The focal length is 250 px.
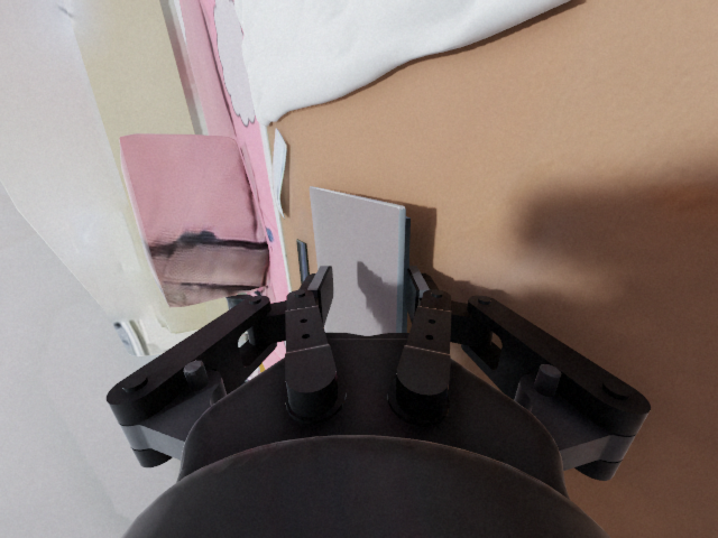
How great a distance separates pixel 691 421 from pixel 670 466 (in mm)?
20

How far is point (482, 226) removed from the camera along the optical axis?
0.119 m

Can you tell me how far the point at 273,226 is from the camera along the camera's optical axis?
0.513 meters

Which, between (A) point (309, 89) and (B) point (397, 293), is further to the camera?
(A) point (309, 89)

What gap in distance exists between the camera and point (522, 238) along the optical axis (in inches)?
4.14

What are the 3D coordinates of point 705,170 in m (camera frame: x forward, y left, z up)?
(0.064, -0.089, 0.025)

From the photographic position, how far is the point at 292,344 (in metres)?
0.073

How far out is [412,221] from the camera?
0.158m

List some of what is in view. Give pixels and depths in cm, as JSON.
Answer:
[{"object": "pink bag", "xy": [193, 266], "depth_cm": 47.1}, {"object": "white paper strip", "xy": [281, 158], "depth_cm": 32.8}]

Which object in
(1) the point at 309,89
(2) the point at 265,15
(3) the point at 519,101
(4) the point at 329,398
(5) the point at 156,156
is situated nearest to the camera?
(4) the point at 329,398

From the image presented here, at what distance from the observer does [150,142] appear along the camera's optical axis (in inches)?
18.46

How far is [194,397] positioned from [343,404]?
0.045 metres

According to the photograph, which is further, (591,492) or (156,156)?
(156,156)

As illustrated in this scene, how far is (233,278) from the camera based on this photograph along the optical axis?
51.6 centimetres

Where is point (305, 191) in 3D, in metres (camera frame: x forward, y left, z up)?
(0.301, 0.064, 0.094)

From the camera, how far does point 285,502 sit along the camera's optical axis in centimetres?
2.2

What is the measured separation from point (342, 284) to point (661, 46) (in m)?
0.194

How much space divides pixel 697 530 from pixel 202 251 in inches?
23.04
